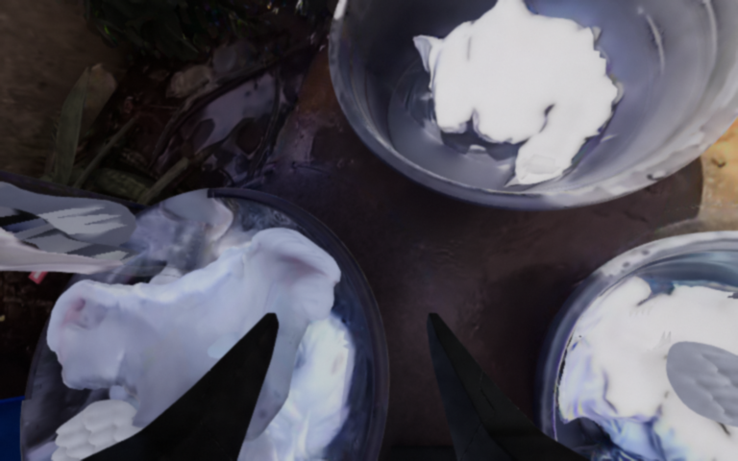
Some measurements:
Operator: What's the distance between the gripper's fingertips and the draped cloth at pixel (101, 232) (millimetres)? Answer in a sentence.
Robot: The gap from the gripper tips to the draped cloth at pixel (101, 232) is around 324 mm.
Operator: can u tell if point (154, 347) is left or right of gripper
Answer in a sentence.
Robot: Relative to the gripper, point (154, 347) is on the left.
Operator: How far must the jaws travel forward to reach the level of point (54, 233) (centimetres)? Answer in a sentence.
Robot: The fingertips would come level with point (54, 233) after a forward move of 8.4 cm.
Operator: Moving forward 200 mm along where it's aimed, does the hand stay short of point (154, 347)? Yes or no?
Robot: No.
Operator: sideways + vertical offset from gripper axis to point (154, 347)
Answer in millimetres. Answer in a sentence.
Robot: The alignment correction needed for point (154, 347) in the gripper frame is 281 mm to the left and 202 mm down.
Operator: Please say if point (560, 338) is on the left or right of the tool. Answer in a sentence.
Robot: Point (560, 338) lies to the gripper's right.
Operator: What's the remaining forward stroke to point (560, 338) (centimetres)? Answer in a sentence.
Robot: The along-axis distance from the fingertips to point (560, 338) works out to 10.9 cm.
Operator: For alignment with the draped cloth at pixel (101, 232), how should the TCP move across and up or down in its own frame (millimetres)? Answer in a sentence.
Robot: The alignment correction needed for the draped cloth at pixel (101, 232) in the gripper's own frame is 287 mm to the left and 39 mm down.
